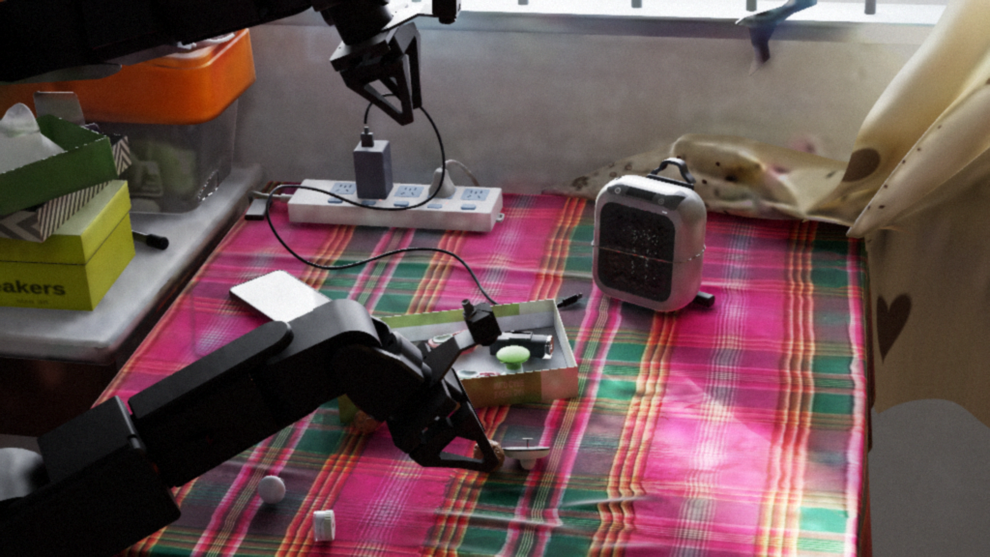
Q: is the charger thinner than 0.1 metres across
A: Yes.
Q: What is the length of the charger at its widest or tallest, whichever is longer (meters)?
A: 0.09 metres.
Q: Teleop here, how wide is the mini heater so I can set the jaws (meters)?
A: 0.13 metres.
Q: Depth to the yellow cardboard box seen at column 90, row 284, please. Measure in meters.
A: 1.98 metres.
